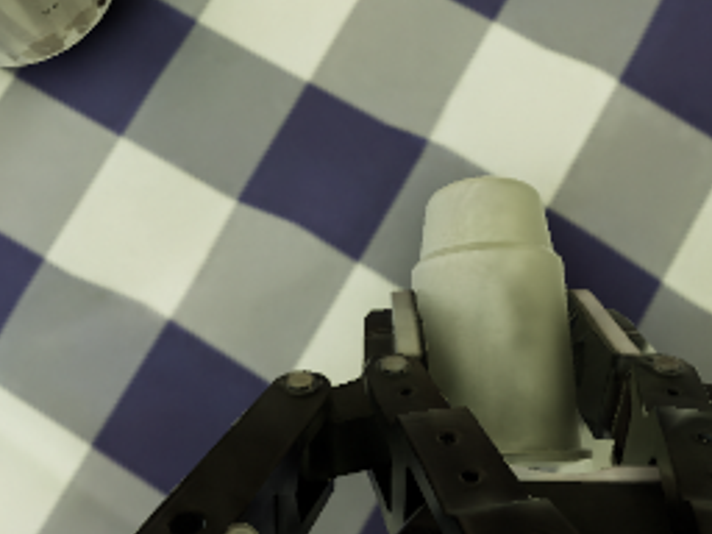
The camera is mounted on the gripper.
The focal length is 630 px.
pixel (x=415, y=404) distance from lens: 111 millimeters.
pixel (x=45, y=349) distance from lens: 186 millimeters.
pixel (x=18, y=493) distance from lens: 178 millimeters.
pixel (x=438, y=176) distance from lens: 195 millimeters.
